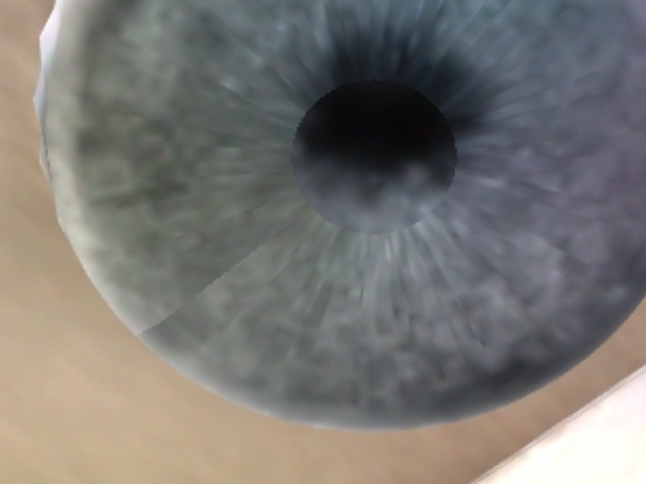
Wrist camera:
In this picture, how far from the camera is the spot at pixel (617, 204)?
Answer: about 92 mm
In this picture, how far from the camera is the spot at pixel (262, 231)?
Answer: about 94 mm
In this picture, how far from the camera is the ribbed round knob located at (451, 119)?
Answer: about 90 mm
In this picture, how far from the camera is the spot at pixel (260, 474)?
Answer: about 132 mm
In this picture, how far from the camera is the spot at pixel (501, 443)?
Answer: about 130 mm
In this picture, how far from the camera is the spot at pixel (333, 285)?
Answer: about 95 mm
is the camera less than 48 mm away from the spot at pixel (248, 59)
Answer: no
